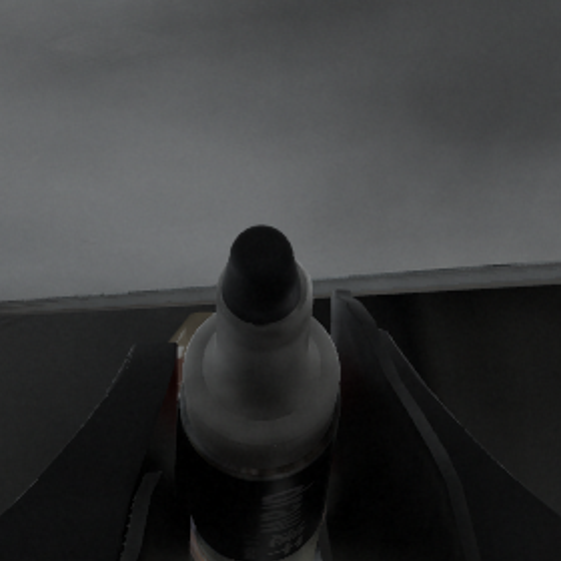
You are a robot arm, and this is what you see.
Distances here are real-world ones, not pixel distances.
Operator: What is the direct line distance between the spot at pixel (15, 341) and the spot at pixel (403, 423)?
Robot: 65 in.
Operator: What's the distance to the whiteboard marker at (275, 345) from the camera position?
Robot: 3 in.
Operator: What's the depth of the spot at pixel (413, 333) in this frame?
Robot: 47 in.
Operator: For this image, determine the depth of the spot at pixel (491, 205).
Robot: 11 in.
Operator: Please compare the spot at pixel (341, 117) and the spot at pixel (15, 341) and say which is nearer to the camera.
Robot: The spot at pixel (341, 117).
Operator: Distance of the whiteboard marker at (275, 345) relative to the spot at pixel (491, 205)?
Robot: 8 in.
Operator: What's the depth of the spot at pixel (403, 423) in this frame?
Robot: 3 in.
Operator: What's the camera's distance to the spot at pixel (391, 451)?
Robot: 4 in.
